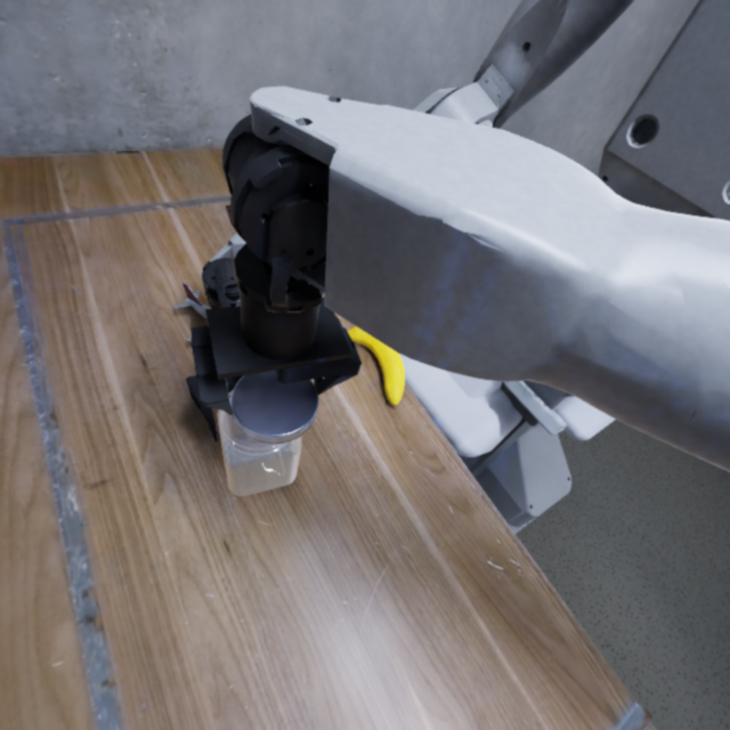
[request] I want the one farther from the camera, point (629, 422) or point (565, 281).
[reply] point (629, 422)
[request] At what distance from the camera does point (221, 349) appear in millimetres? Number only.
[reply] 291
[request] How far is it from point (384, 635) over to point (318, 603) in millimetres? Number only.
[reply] 79
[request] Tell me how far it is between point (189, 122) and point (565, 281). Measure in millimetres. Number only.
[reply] 1045
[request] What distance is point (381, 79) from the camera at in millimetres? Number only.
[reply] 1054
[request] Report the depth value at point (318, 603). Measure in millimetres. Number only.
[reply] 431
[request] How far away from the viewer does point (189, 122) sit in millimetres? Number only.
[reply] 909
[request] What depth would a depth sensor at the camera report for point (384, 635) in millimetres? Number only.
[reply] 425
